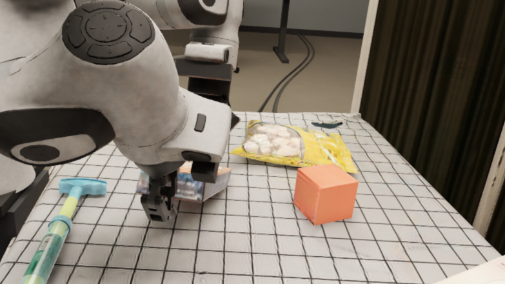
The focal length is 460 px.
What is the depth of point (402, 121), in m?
1.454
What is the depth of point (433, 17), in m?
1.308
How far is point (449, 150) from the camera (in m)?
1.312
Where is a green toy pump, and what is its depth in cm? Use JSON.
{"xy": [39, 272], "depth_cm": 52.8}
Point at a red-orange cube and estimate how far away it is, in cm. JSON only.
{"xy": [333, 195], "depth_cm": 70.5}
